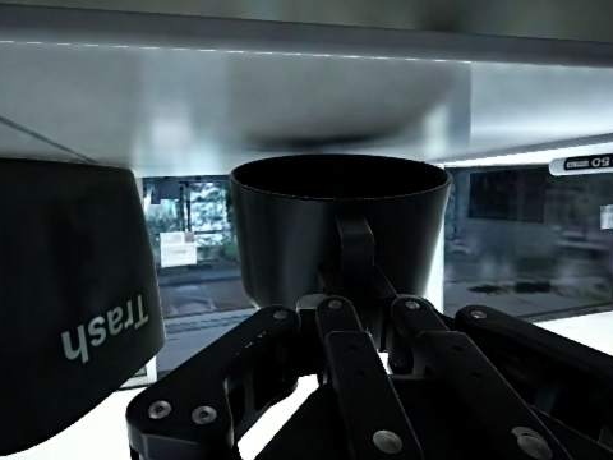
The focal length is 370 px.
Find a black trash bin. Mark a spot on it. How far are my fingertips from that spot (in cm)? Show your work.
Where the fingertips would meet: at (346, 282), depth: about 16.7 cm
Black trash bin: at (22, 271), depth: about 22.1 cm
Ahead = object depth - fingertip depth = 22.1 - 16.7 = 5.4 cm
Right of the fingertips: about -18.2 cm
Down from the fingertips: about 0.1 cm
Straight-line distance = sqrt(ahead^2 + right^2 + down^2) = sqrt(5.4^2 + (-18.2)^2 + 0.1^2) = 19.0 cm
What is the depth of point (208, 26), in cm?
7.0
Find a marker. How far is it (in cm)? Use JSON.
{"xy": [580, 165], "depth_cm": 34.7}
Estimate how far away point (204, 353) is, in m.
0.097
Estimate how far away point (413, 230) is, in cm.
17.5
